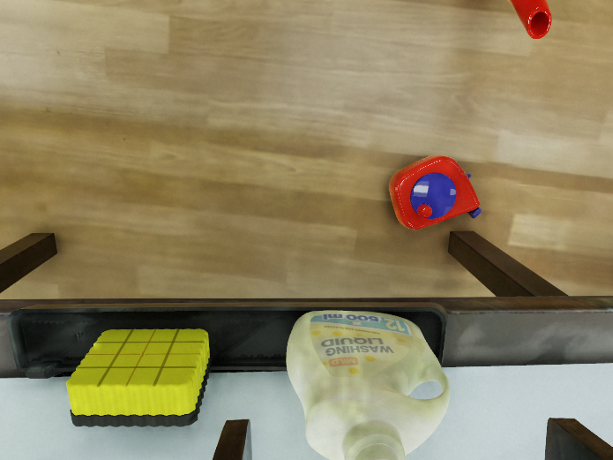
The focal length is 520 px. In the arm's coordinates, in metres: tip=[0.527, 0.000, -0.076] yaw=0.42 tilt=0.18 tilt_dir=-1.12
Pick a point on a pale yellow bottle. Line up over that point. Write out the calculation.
Pale yellow bottle: pixel (377, 421)
Where the gripper would land: (383, 413)
Gap right in the image ≈ -0.002 m
Gap up in the image ≈ 0.000 m
Image right, in the arm's axes = (cos(yaw), sin(yaw)) = (cos(0.42), sin(0.42)) = (0.913, 0.408)
Image up, in the arm's axes = (-sin(yaw), cos(yaw)) = (-0.408, 0.913)
Move = gap right · image right + gap up · image up = -0.002 · (0.913, 0.408) + 0.000 · (-0.408, 0.913) = (-0.002, -0.001) m
Goal = tip + move = (0.527, 0.000) + (-0.002, -0.001) = (0.525, -0.001) m
Distance to move = √((-0.002)² + (-0.001)²) = 0.002 m
Already lined up (within 0.02 m)? 0.002 < 0.02, so yes
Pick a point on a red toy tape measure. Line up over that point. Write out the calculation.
Red toy tape measure: pixel (442, 190)
Where the gripper would land: (383, 413)
Gap right in the image ≈ 0.086 m
Gap up in the image ≈ 0.029 m
Image right, in the arm's axes = (cos(yaw), sin(yaw)) = (cos(0.42), sin(0.42)) = (0.913, 0.408)
Image up, in the arm's axes = (-sin(yaw), cos(yaw)) = (-0.408, 0.913)
Move = gap right · image right + gap up · image up = 0.086 · (0.913, 0.408) + 0.029 · (-0.408, 0.913) = (0.067, 0.062) m
Goal = tip + move = (0.527, 0.000) + (0.067, 0.062) = (0.594, 0.062) m
Distance to move = √(0.067² + 0.062²) = 0.091 m
Already lined up (within 0.02 m)? 0.091 ≥ 0.02, so no
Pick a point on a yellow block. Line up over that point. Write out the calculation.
Yellow block: pixel (142, 359)
Where the gripper would land: (383, 413)
Gap right in the image ≈ -0.093 m
Gap up in the image ≈ -0.003 m
Image right, in the arm's axes = (cos(yaw), sin(yaw)) = (cos(0.42), sin(0.42)) = (0.913, 0.408)
Image up, in the arm's axes = (-sin(yaw), cos(yaw)) = (-0.408, 0.913)
Move = gap right · image right + gap up · image up = -0.093 · (0.913, 0.408) + (-0.003) · (-0.408, 0.913) = (-0.084, -0.041) m
Goal = tip + move = (0.527, 0.000) + (-0.084, -0.041) = (0.443, -0.041) m
Distance to move = √((-0.084)² + (-0.041)²) = 0.093 m
Already lined up (within 0.02 m)? 0.093 ≥ 0.02, so no
